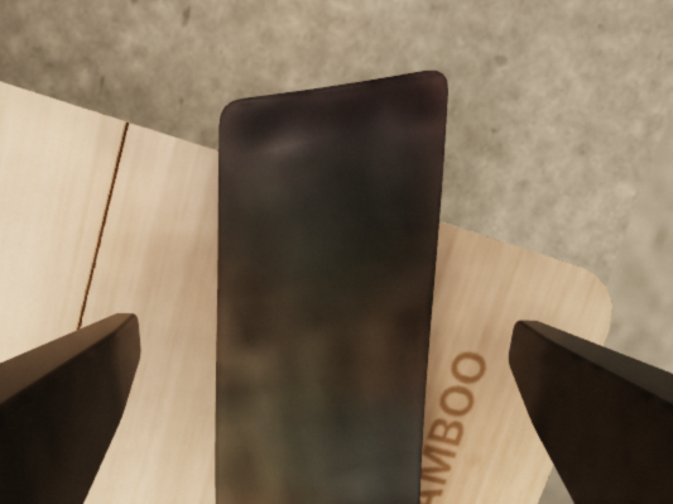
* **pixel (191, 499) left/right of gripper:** Left
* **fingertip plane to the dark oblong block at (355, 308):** 7 mm
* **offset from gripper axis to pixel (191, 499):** 37 mm left / 64 mm down
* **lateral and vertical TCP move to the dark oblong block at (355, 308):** 7 mm right / 4 mm up
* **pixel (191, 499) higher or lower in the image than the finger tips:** Lower
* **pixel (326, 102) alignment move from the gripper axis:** 0 mm right / 48 mm up
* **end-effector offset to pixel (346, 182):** 5 mm right / 32 mm up / 12 mm forward
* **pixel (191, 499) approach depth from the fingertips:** 20 mm
